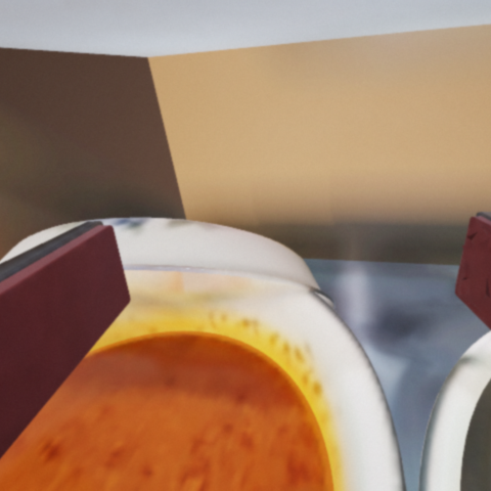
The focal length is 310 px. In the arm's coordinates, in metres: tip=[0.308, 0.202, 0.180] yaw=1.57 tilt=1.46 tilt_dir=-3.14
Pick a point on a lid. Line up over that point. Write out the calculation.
Lid: at (136, 249)
Where the gripper would land: (304, 478)
Error right in the picture ≈ -0.062 m
Error up in the picture ≈ 0.043 m
Picture right, in the arm's axes = (cos(yaw), sin(yaw)) = (cos(1.57), sin(1.57)) = (0.001, 1.000)
Picture up, in the arm's axes = (-sin(yaw), cos(yaw)) = (-1.000, 0.001)
Move = error right * picture right + error up * picture up = -0.062 * (0.001, 1.000) + 0.043 * (-1.000, 0.001) = (-0.043, -0.062) m
Target = tip + move = (0.308, 0.202) + (-0.043, -0.062) = (0.265, 0.140) m
Distance to move = sqrt((-0.043)^2 + (-0.062)^2) = 0.075 m
Lined up before the move (within 0.02 m)? 0.075 >= 0.02, so no
